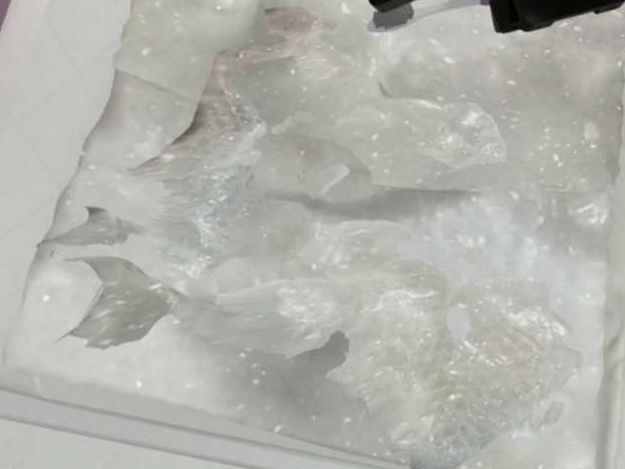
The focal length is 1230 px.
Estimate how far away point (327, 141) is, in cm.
71.8
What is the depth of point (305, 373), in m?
0.665
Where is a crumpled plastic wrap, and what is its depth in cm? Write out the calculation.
Position in the image: (350, 181)
Opposite edges: (103, 110), (609, 235)
Span in the image = √((609 - 103)² + (235 - 110)²) = 521 px
Physical span ≈ 30.2 cm
Distance from the camera = focal length · physical span / span in the image = 1230 · 30.2 / 521 = 71.3 cm
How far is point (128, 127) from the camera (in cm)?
70.9
